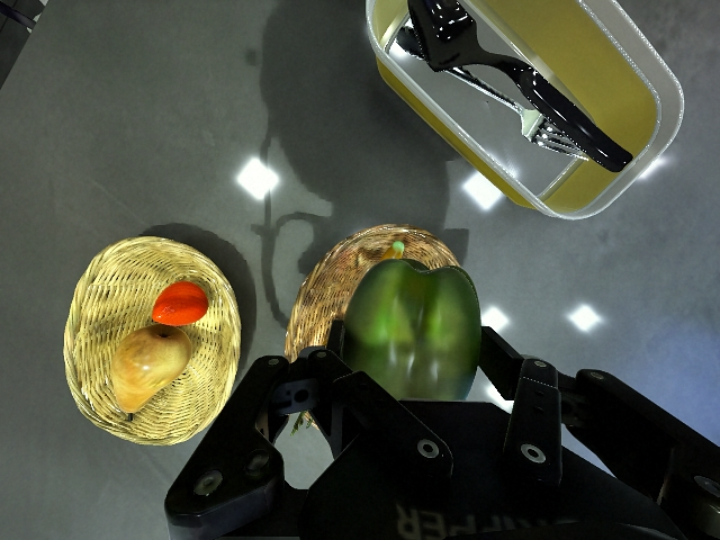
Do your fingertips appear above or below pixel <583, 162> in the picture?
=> below
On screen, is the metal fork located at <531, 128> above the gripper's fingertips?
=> yes
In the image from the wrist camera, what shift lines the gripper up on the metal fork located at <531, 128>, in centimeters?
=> right: 13.3, up: 14.9
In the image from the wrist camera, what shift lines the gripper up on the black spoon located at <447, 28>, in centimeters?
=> right: 4.6, up: 22.9
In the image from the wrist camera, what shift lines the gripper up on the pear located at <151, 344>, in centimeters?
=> left: 23.2, down: 5.3
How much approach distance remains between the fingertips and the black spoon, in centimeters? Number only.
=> 12.1
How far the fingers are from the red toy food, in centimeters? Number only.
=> 22.8
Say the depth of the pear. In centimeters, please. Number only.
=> 25.4
